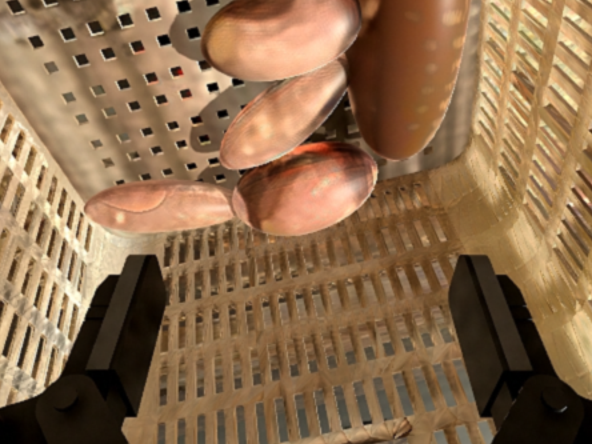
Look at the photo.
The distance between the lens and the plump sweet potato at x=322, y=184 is 36.2 cm.
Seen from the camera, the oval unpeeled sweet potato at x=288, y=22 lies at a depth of 27.4 cm.
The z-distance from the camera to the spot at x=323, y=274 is 38.9 cm.
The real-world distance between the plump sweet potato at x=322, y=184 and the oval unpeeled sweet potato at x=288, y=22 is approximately 12.5 cm.
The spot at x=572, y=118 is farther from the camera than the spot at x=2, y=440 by 15.5 cm.
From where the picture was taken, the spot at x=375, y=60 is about 29.4 cm away.
